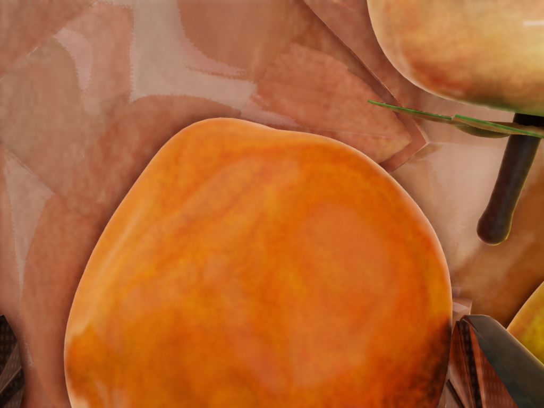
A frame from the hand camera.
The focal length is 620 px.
**Question:** Say whether the point at 280,389 is located less than 1 in from the camera that shot this.
**Answer:** no

**Question:** What's the distance to the point at 167,107 from the camera position?
**Answer:** around 4.4 in

**Question:** Find which of the point at 288,286 and the point at 291,101 lies farther from the camera.
**Answer:** the point at 291,101

**Question:** what depth is the point at 177,362 at
**Answer:** around 3.0 in

**Question:** If I drew a straight line from the point at 167,107 to the point at 436,9, how long would it be?
**Answer:** around 2.3 in

**Question:** How far away from the viewer does the point at 436,9 sit?
**Answer:** around 2.8 in

**Question:** What's the z-distance of the point at 464,59 from the camera?
**Answer:** around 2.8 in

**Question:** If you measured straight from the point at 280,389 to the point at 291,101 with a ruler, what would you get?
**Answer:** around 2.4 in

